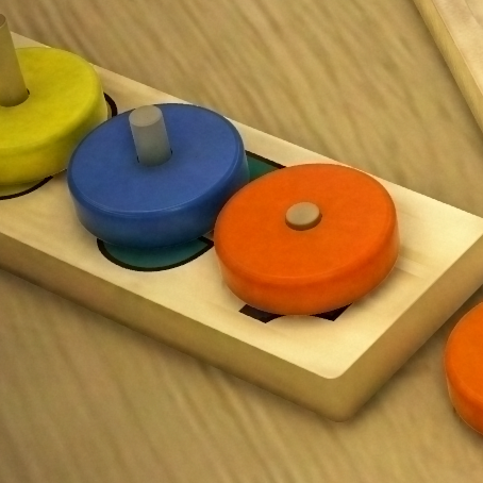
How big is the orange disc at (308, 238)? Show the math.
Real size ≈ 3.7 cm
Edge pixels: (217, 259), (397, 219)
Size in pixels = √((397 - 217)² + (259 - 219)²) = 184 px
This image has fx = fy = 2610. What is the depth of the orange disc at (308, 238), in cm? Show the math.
Distance = focal length × real size / size in pixels = 2610 × 3.7 / 184 = 52.5 cm
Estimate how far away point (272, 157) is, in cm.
55.8
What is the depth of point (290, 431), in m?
0.512
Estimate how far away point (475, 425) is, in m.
0.505
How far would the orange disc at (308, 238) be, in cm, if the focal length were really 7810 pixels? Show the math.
Distance = focal length × real size / size in pixels = 7810 × 3.7 / 184 = 157.0 cm
